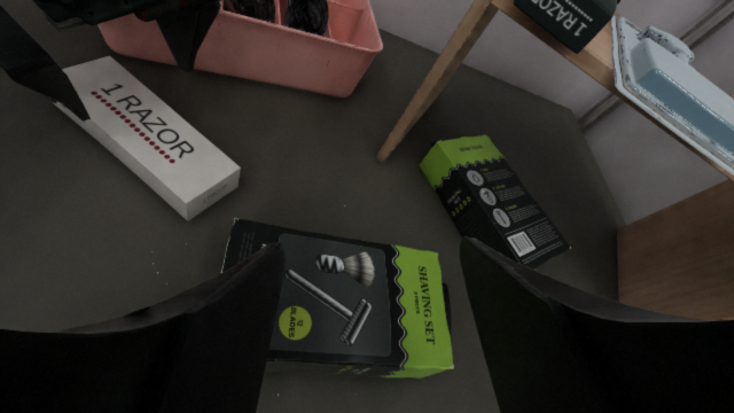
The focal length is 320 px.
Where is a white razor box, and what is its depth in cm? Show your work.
Position in the image: (116, 102)
Edge pixels: (68, 66), (220, 199)
Span in the image = √((220 − 68)² + (199 − 66)²) = 202 px
True span ≈ 17.2 cm
Depth = focal length × true span ÷ span in the image = 320 × 17.2 ÷ 202 = 27.2 cm
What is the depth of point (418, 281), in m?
0.281
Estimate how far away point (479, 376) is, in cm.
31.3
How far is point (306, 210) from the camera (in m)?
0.337
